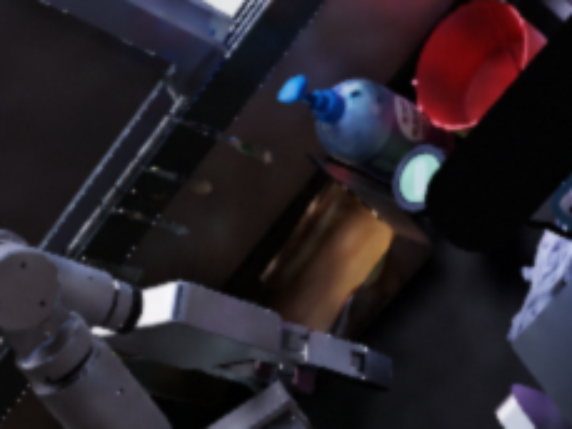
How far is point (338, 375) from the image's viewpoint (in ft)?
3.626

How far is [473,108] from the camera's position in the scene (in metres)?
1.479

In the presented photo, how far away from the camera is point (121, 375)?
0.947 metres

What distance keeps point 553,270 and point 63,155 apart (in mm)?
626

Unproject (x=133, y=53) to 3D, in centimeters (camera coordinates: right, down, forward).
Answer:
(-18.5, -19.6, 132.8)

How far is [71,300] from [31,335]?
6.5cm

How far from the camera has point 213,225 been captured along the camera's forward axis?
1541 millimetres

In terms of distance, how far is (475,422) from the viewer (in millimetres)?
1334

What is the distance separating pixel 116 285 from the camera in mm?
1011

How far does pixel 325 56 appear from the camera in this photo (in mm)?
1425

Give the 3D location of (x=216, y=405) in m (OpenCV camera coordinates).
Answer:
(-0.107, 0.295, 1.677)

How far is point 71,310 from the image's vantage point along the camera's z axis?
97.4 cm

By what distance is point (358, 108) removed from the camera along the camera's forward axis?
1.370 meters

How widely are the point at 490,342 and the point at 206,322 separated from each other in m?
0.491

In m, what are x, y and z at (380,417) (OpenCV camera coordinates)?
(0.127, 0.272, 1.444)
